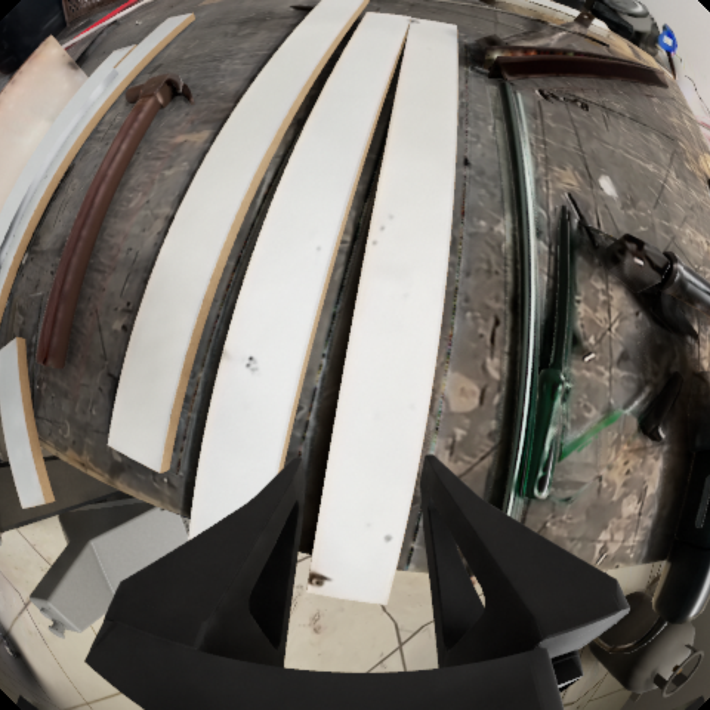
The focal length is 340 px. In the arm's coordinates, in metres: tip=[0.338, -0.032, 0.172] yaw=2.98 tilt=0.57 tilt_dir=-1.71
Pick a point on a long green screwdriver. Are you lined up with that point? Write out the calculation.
Long green screwdriver: at (545, 434)
Going straight down, the gripper lands at: (362, 435)
Gap right in the image ≈ 0.133 m
Gap up in the image ≈ -0.001 m
Image right, in the arm's axes = (cos(yaw), sin(yaw)) = (cos(2.98), sin(2.98)) = (-0.987, 0.161)
Image up, in the arm's axes = (-sin(yaw), cos(yaw)) = (-0.161, -0.987)
Move = gap right × image right + gap up × image up = 0.133 × (-0.987, 0.161) + (-0.001) × (-0.161, -0.987) = (-0.131, 0.022) m
Target = tip + move = (0.338, -0.032) + (-0.131, 0.022) = (0.207, -0.010) m
Distance to move = √((-0.131)² + 0.022²) = 0.133 m
Lined up (within 0.02 m)? 0.133 ≥ 0.02, so no
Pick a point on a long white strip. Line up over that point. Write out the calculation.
Long white strip: at (255, 340)
Going straight down, the gripper lands at: (362, 435)
Gap right in the image ≈ -0.078 m
Gap up in the image ≈ 0.063 m
Image right, in the arm's axes = (cos(yaw), sin(yaw)) = (cos(2.98), sin(2.98)) = (-0.987, 0.161)
Image up, in the arm's axes = (-sin(yaw), cos(yaw)) = (-0.161, -0.987)
Move = gap right × image right + gap up × image up = -0.078 × (-0.987, 0.161) + 0.063 × (-0.161, -0.987) = (0.067, -0.075) m
Target = tip + move = (0.338, -0.032) + (0.067, -0.075) = (0.405, -0.107) m
Distance to move = √(0.067² + (-0.075)²) = 0.101 m
Lined up to begin with (within 0.02 m)? 0.101 ≥ 0.02, so no
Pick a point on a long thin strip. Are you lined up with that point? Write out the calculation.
Long thin strip: at (518, 176)
Going straight down, the gripper lands at: (362, 435)
Gap right in the image ≈ 0.136 m
Gap up in the image ≈ 0.219 m
Image right, in the arm's axes = (cos(yaw), sin(yaw)) = (cos(2.98), sin(2.98)) = (-0.987, 0.161)
Image up, in the arm's axes = (-sin(yaw), cos(yaw)) = (-0.161, -0.987)
Move = gap right × image right + gap up × image up = 0.136 × (-0.987, 0.161) + 0.219 × (-0.161, -0.987) = (-0.169, -0.194) m
Target = tip + move = (0.338, -0.032) + (-0.169, -0.194) = (0.169, -0.226) m
Distance to move = √((-0.169)² + (-0.194)²) = 0.257 m
Lined up (within 0.02 m)? 0.257 ≥ 0.02, so no
